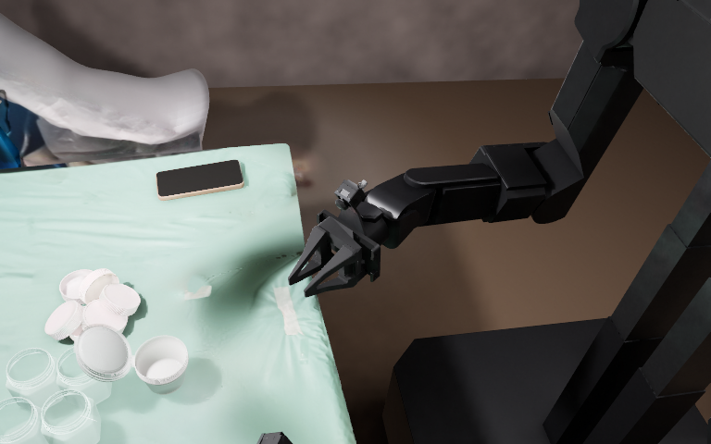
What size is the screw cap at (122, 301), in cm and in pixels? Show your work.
Actual span ≈ 5.6 cm
Endpoints: (101, 290), (136, 308)
Span in the image = √((136 − 101)² + (308 − 290)²) = 39 px
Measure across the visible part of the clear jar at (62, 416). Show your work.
Actual span ≈ 7.1 cm
Endpoints: (40, 416), (99, 416)
Span in the image = 99 − 40 = 59 px
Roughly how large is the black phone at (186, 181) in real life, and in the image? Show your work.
Actual span ≈ 15.7 cm
Endpoints: (156, 186), (242, 173)
Span in the image = √((242 − 156)² + (186 − 173)²) = 87 px
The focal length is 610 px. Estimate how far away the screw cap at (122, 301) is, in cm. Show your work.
Depth = focal length × actual span ÷ span in the image = 610 × 5.6 ÷ 39 = 87.6 cm
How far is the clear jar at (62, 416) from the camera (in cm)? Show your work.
Depth = focal length × actual span ÷ span in the image = 610 × 7.1 ÷ 59 = 73.4 cm
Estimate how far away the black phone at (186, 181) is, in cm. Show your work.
Depth = focal length × actual span ÷ span in the image = 610 × 15.7 ÷ 87 = 110.1 cm
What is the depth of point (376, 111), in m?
2.369
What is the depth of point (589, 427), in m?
1.127
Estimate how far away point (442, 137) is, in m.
2.281
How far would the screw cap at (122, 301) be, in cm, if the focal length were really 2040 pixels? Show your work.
Depth = focal length × actual span ÷ span in the image = 2040 × 5.6 ÷ 39 = 292.9 cm
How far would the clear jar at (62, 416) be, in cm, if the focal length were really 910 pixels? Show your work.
Depth = focal length × actual span ÷ span in the image = 910 × 7.1 ÷ 59 = 109.5 cm
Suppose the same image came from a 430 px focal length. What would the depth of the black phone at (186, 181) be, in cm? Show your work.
Depth = focal length × actual span ÷ span in the image = 430 × 15.7 ÷ 87 = 77.6 cm
